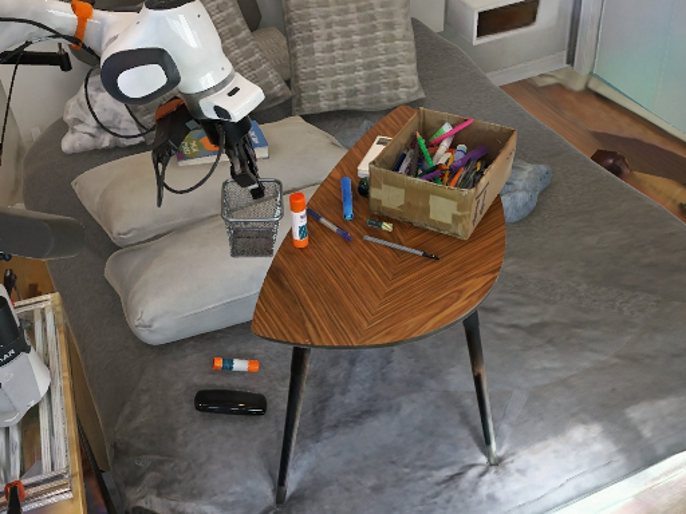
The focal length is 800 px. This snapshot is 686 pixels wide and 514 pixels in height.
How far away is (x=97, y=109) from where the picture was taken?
259.9cm

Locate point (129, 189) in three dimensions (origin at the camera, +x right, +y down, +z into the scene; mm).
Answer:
(-523, -166, 1963)

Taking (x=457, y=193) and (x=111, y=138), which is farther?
(x=111, y=138)

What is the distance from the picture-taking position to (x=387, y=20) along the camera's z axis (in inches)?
108.87

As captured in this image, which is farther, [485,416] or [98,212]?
[98,212]

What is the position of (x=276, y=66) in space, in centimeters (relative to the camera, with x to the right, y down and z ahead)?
(-23.7, -68.3, 287.0)

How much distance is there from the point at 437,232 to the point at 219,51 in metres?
0.531

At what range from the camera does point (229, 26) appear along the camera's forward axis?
102.25 inches

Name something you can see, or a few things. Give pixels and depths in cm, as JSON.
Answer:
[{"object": "cardboard box", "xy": [438, 214], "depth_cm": 143.4}, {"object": "grey mesh cup", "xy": [251, 244], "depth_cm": 136.3}, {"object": "black case", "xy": [237, 404], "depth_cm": 173.8}]

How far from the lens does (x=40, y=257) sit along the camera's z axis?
0.565 metres

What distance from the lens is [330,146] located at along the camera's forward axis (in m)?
2.213

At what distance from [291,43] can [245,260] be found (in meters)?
1.102

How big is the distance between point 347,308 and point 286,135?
99.1 centimetres

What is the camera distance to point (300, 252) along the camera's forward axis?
4.708 ft

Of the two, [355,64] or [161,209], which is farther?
[355,64]

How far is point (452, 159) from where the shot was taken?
1.528m

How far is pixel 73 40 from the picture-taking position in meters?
1.188

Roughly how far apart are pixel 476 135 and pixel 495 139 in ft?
0.129
